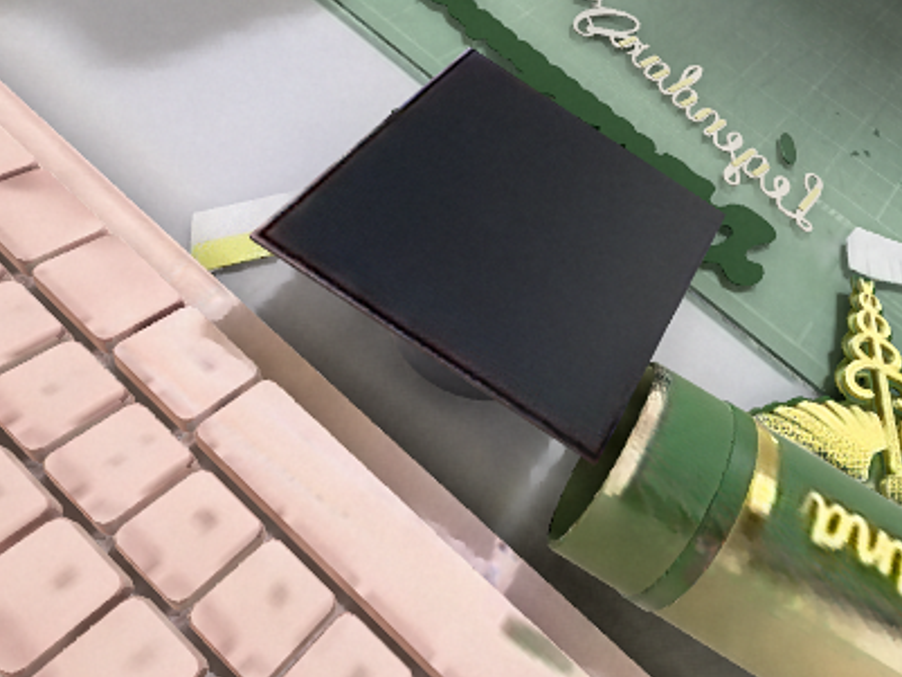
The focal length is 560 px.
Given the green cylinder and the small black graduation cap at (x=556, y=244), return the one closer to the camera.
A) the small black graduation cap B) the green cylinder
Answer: B)
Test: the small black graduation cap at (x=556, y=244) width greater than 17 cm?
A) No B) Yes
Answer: A)
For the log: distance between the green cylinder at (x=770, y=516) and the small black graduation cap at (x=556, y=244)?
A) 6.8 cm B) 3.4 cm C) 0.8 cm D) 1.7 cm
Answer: A)
